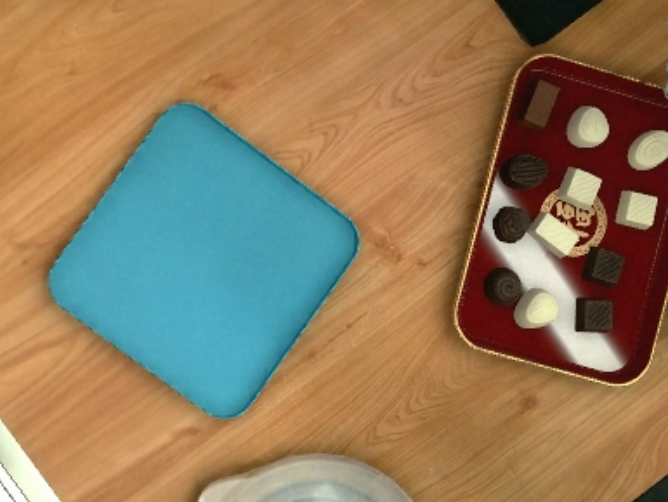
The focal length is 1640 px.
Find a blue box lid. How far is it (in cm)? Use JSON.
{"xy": [209, 270], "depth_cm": 126.5}
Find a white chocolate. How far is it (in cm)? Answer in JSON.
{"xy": [528, 311], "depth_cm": 128.3}
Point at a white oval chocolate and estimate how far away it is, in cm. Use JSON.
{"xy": [641, 151], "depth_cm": 129.9}
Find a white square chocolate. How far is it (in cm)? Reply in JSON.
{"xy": [634, 209], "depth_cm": 129.5}
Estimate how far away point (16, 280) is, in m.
1.247
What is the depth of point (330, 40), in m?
1.278
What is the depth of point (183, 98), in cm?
126.3
